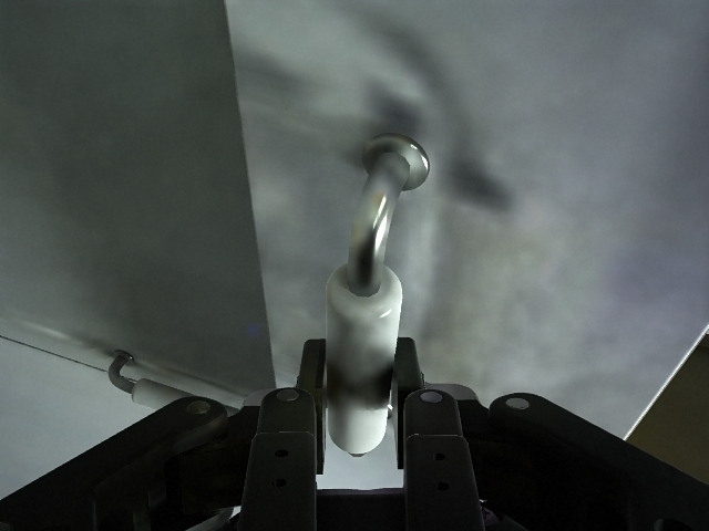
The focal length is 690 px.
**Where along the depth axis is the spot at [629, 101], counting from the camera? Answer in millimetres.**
The camera is 129 mm from the spot at [629, 101].

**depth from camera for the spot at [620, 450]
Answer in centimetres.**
Maybe 12.8 cm.

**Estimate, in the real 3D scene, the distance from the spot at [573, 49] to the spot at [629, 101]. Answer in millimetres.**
15 mm

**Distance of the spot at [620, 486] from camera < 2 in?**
No

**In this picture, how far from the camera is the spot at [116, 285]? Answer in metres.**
That's 0.428 m.

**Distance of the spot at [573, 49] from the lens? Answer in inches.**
Somewhere near 4.9 in.

